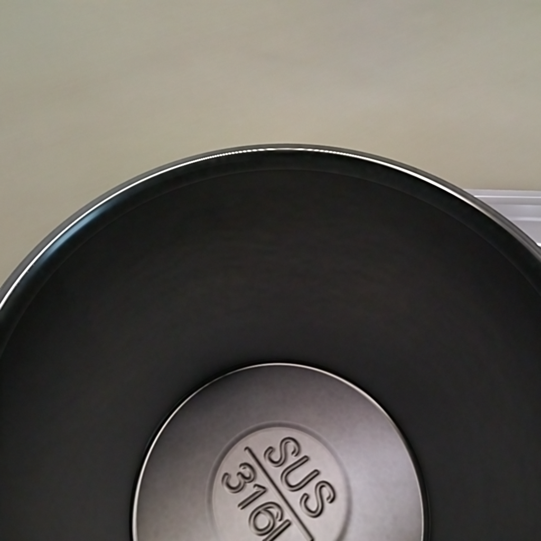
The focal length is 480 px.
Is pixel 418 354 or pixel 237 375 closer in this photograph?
pixel 418 354

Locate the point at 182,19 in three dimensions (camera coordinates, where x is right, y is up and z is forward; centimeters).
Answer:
(-5.2, 14.8, 28.0)

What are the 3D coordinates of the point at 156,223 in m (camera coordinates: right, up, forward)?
(-0.021, 0.008, 0.086)

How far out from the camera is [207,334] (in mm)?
122

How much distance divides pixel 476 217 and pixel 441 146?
148 mm

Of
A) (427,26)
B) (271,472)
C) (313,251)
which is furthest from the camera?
(427,26)

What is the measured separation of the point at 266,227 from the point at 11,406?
0.055 m

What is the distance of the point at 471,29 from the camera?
0.879 feet

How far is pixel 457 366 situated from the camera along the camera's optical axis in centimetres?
9.6

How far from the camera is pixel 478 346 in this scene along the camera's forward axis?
0.287 feet

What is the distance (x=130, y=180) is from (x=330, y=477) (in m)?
0.091

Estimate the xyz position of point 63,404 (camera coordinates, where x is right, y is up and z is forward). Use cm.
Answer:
(-3.6, -2.3, 8.2)

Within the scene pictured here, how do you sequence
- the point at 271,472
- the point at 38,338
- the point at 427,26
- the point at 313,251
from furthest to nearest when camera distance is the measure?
1. the point at 427,26
2. the point at 271,472
3. the point at 313,251
4. the point at 38,338

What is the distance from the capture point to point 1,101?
236 millimetres

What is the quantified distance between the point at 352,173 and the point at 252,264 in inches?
1.30

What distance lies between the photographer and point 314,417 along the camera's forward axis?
0.436 feet

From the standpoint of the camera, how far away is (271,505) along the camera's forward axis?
11.9 centimetres

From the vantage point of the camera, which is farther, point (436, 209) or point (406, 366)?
point (406, 366)

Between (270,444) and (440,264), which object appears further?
(270,444)

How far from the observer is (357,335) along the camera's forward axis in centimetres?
12.1

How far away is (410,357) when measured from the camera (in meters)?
0.111

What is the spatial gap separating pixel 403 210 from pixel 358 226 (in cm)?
1.1

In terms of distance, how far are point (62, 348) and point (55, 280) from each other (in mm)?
13
